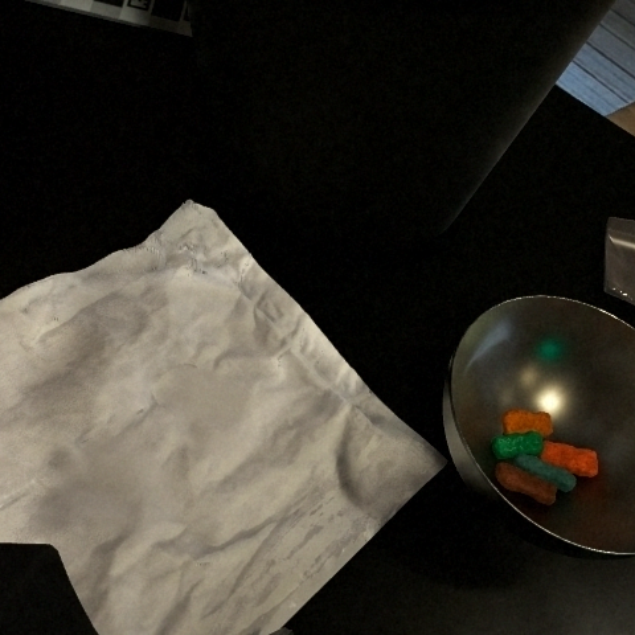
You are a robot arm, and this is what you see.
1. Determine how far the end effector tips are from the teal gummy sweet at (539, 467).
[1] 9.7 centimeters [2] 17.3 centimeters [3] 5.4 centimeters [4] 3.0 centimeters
2
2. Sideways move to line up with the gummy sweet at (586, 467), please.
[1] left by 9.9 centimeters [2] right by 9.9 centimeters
2
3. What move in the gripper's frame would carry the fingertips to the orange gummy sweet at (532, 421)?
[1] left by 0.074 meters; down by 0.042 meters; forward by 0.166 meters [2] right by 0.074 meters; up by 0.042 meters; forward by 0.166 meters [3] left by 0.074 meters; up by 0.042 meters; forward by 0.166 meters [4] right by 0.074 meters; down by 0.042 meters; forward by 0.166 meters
4
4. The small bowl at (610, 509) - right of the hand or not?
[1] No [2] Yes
2
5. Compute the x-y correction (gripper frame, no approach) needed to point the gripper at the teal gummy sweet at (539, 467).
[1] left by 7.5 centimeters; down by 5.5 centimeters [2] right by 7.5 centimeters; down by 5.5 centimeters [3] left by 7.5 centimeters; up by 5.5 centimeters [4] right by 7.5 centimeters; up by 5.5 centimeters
2
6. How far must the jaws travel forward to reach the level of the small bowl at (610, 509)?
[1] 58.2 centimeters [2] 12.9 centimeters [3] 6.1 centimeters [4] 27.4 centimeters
2
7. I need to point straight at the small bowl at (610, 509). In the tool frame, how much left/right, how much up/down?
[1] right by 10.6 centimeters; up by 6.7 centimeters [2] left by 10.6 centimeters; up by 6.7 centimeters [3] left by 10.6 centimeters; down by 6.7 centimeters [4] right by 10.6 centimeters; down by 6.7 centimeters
4
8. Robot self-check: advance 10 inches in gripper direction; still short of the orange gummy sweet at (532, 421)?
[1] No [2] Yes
1
